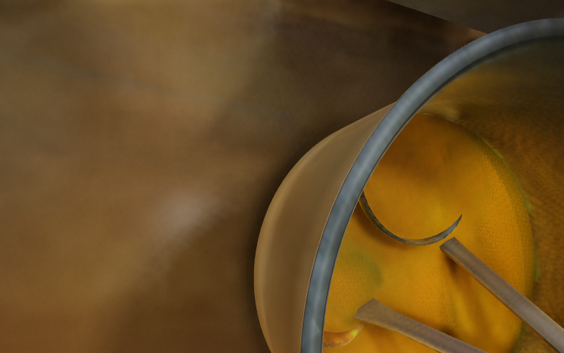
Is pixel x=263, y=308 or is pixel x=427, y=162 the farther one from the camera? Return JSON. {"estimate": "pixel x=427, y=162"}
What's the length of the vector from the steel ladle @ x=394, y=323 to pixel x=538, y=71, in cm? Return JSON. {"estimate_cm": 12.3}
Need depth of pixel x=538, y=71 from the camera. Use cm. Return JSON. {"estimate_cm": 17.7}
What depth would a depth sensor at the camera report for the steel ladle @ x=394, y=323, in cm? Return JSON. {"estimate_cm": 21.9}
I'd like the distance from the camera to pixel x=398, y=279. Use cm. Return JSON. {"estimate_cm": 23.3}
Give me the depth of pixel x=352, y=153. Use cm. Return JSON. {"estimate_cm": 15.2}
Guess how far pixel x=395, y=112 is from the lens. Use cm. Return JSON. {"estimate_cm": 12.7}
